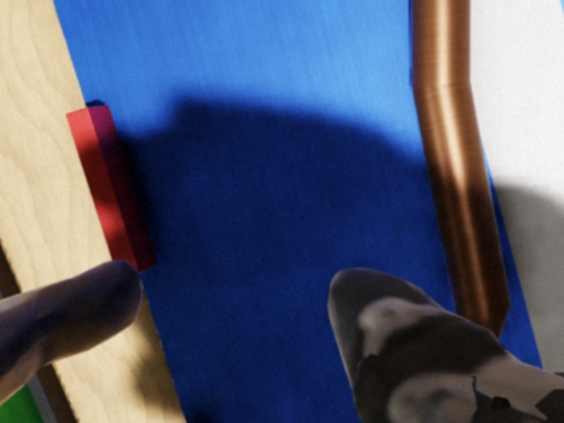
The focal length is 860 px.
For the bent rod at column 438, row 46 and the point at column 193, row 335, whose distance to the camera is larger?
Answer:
The point at column 193, row 335.
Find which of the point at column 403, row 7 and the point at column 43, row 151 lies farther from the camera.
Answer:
The point at column 43, row 151.
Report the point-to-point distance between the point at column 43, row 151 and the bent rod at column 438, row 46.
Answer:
Roughly 0.109 meters.
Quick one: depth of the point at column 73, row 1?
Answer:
Roughly 0.204 meters.
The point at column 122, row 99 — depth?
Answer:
Roughly 0.205 meters.
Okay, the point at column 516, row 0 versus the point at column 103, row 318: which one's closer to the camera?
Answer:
The point at column 103, row 318.
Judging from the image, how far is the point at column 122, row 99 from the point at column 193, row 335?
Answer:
Roughly 0.060 meters.
